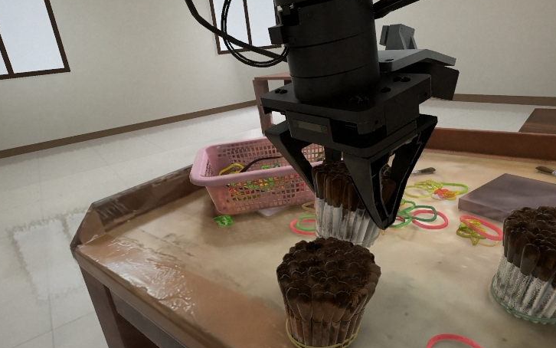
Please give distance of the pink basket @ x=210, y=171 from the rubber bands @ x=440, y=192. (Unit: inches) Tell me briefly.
~11.6 inches
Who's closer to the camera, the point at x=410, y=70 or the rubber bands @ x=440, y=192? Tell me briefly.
The point at x=410, y=70 is in front.
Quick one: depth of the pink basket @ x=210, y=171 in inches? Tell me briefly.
It's roughly 19.2 inches from the lens.
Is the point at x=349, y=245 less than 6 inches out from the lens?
no
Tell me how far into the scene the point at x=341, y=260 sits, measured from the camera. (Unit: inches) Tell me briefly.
Estimated at 8.7 inches.
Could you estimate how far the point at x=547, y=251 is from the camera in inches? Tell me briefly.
8.0 inches, roughly.
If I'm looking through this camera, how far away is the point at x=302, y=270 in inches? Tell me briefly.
The camera is 8.4 inches from the point at x=302, y=270.
